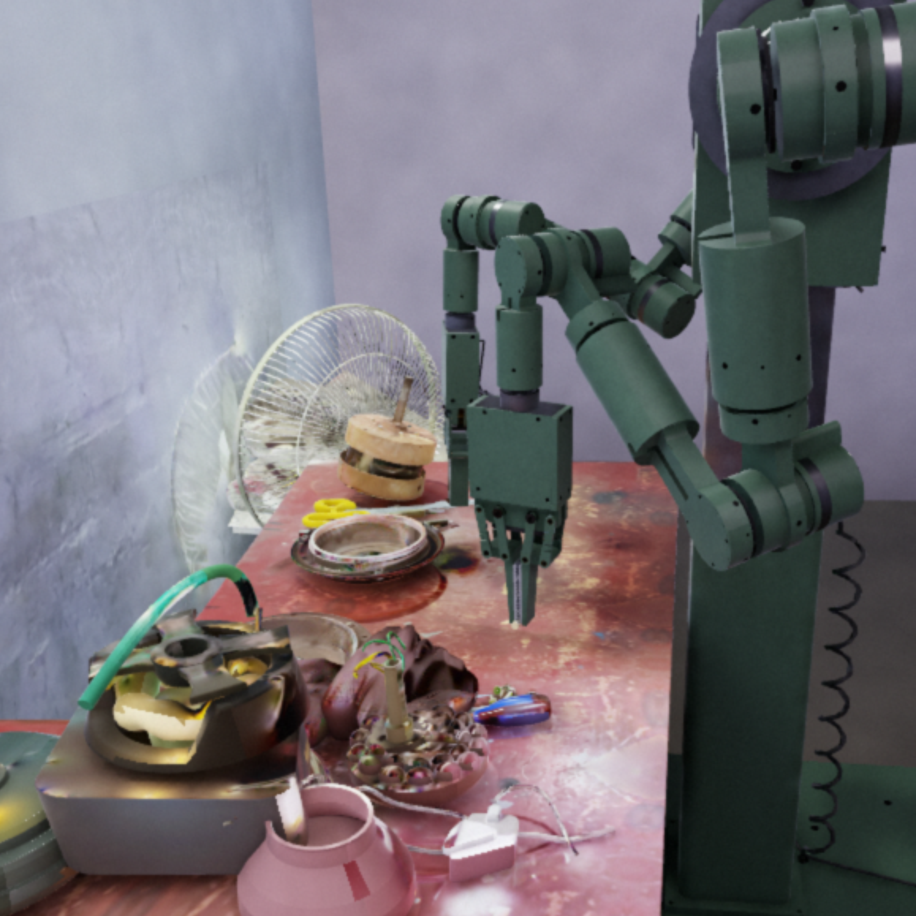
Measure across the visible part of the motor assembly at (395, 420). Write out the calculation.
Real size ≈ 18.6 cm
Edges: (375, 498), (408, 375)
Apparent size = √((408 − 375)² + (498 − 375)²) = 127 px
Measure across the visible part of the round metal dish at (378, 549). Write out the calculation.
Real size ≈ 19.5 cm
Edges: (291, 549), (442, 549)
Apparent size = 442 − 291 = 151 px
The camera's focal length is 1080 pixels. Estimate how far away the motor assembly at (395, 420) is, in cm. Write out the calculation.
Depth = focal length × real size / apparent size = 1080 × 18.6 / 127 = 158.2 cm
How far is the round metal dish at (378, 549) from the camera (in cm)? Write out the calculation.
Depth = focal length × real size / apparent size = 1080 × 19.5 / 151 = 139.5 cm
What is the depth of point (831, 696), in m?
2.492
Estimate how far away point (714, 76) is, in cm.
92.8
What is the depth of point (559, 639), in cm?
121.1
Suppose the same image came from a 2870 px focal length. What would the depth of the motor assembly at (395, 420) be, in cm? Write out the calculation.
Depth = focal length × real size / apparent size = 2870 × 18.6 / 127 = 420.3 cm
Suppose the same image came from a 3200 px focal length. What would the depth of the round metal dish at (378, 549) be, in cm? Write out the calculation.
Depth = focal length × real size / apparent size = 3200 × 19.5 / 151 = 413.2 cm
